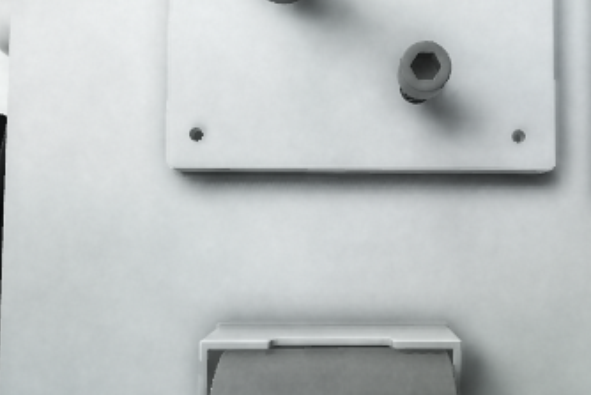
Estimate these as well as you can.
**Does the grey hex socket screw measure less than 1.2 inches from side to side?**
yes

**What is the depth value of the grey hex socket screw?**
around 5.1 inches

